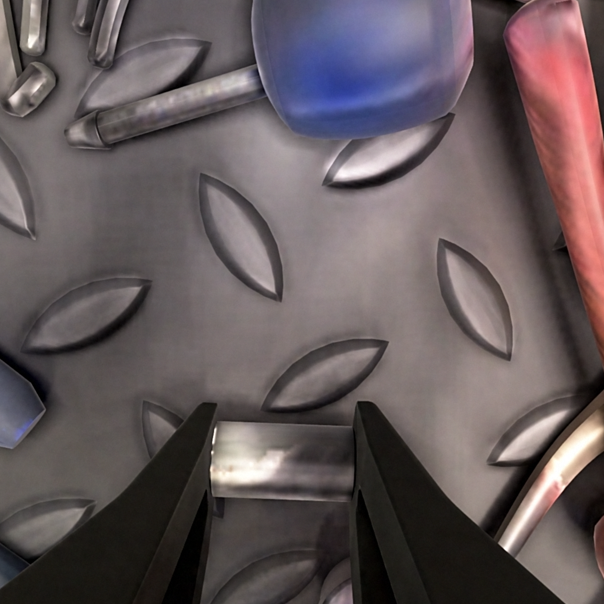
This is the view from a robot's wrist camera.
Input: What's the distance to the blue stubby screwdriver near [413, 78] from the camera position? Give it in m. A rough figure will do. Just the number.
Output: 0.09
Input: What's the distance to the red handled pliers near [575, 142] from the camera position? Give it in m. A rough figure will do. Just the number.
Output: 0.10
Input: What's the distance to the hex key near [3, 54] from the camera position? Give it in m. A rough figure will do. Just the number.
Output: 0.11
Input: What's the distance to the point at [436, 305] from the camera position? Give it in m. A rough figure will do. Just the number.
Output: 0.13
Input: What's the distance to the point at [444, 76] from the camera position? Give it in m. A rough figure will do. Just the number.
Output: 0.09
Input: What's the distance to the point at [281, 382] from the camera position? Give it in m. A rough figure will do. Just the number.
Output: 0.13
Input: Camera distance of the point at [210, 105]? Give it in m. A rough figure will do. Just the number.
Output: 0.11
